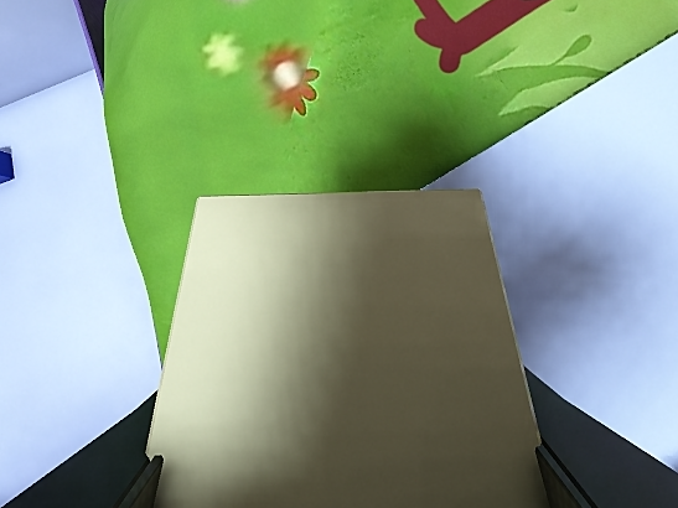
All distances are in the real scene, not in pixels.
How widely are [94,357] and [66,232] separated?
3.94 inches

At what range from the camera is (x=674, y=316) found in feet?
0.546

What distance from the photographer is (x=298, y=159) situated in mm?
201

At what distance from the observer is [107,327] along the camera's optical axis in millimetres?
339

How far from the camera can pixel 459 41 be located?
18.8 cm

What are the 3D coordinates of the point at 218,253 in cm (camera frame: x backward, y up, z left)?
(-6.8, 0.1, 1.9)

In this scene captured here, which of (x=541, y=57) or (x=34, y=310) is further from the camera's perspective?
(x=34, y=310)

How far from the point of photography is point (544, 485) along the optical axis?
56mm

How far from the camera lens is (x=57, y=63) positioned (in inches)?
13.14

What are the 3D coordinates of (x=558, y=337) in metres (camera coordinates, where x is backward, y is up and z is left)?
(-0.173, -0.029, -0.087)

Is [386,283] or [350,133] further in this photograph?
[350,133]

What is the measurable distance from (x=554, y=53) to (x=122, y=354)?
344 mm

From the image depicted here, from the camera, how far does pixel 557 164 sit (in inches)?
6.86

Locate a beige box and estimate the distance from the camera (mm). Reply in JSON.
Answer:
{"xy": [372, 399], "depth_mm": 60}

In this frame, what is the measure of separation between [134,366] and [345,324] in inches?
12.40

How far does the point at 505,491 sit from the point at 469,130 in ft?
0.549

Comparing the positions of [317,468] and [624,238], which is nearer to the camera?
[317,468]

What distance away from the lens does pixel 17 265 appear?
0.354m
